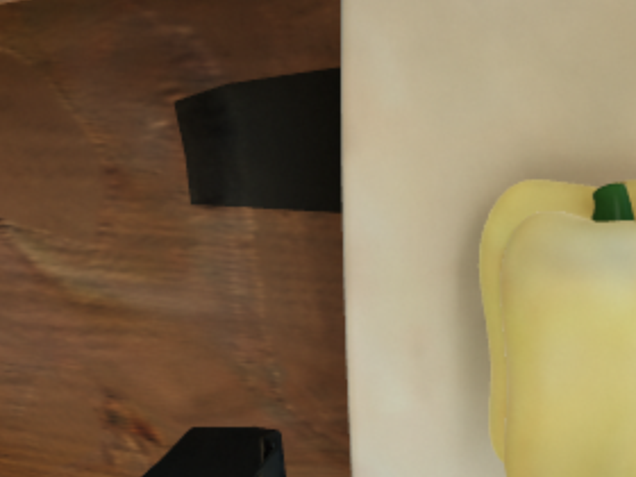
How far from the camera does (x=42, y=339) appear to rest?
0.29 meters

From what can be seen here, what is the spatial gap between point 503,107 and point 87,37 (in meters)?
0.17

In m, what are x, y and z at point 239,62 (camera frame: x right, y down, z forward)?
(-0.027, -0.058, 0.241)

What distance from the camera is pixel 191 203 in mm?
262

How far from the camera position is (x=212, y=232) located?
0.870 feet

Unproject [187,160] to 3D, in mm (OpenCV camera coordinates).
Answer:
(-46, -27, 256)

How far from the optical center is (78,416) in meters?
0.31

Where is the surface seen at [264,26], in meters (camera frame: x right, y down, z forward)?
(-0.018, -0.069, 0.235)

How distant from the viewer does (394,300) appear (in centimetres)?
15.3

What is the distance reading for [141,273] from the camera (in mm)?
276

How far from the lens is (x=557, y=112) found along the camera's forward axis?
5.25 inches

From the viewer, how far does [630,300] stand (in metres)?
0.10

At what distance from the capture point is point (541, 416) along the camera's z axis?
11.8 cm
